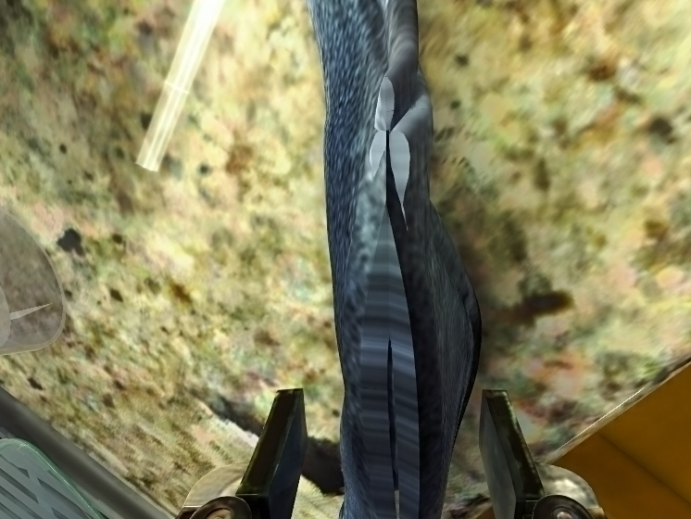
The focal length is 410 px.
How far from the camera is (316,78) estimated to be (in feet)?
0.50

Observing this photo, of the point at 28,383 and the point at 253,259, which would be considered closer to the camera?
the point at 253,259

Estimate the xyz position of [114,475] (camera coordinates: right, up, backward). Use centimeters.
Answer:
(-14.8, -14.0, -29.0)

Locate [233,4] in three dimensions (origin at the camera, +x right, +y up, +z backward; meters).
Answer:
(-0.039, 0.093, -0.154)

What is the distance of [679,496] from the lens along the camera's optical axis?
12.64 inches

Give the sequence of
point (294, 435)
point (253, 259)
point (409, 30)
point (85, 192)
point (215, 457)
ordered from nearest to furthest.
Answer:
point (409, 30) < point (294, 435) < point (253, 259) < point (85, 192) < point (215, 457)

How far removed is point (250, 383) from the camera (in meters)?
0.22

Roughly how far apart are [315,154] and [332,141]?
0.04 meters

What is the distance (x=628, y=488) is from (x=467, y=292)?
0.936 ft

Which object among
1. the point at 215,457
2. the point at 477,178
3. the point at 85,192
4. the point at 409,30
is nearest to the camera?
the point at 409,30

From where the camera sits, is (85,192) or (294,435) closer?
(294,435)

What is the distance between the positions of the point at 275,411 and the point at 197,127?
121mm

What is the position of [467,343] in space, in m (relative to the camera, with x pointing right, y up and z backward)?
(0.043, -0.029, -0.139)

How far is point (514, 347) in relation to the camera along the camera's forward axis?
0.517ft

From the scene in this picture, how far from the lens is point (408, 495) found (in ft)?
0.38

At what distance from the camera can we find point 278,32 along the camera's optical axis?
151 millimetres

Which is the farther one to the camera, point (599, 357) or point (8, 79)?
point (8, 79)

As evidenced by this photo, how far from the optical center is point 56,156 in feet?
0.69

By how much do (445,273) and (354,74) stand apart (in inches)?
2.31

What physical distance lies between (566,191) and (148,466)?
28.6 centimetres

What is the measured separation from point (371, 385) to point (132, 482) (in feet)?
0.83

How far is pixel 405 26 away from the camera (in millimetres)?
85

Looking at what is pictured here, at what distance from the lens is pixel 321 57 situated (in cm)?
12.9
